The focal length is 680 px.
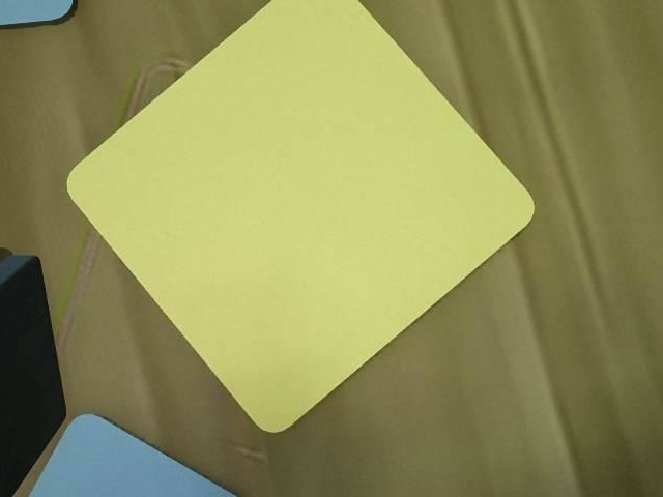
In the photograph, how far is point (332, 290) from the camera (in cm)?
14.8

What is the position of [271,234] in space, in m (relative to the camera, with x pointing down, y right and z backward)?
(-0.003, -0.013, -0.150)

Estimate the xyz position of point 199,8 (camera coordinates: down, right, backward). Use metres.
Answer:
(-0.055, -0.030, -0.156)

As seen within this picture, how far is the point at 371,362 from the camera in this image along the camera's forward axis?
0.489 ft

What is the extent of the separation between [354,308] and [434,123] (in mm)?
44

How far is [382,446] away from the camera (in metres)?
0.148

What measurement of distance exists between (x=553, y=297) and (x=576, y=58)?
5.3 cm

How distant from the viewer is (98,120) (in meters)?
0.155

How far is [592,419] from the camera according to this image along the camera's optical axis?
14.6cm

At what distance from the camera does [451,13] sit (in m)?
0.153

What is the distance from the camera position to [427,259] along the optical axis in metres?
0.148

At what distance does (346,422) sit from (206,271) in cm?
4.5

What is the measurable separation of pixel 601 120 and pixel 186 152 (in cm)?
9.2

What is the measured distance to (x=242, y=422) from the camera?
0.149m
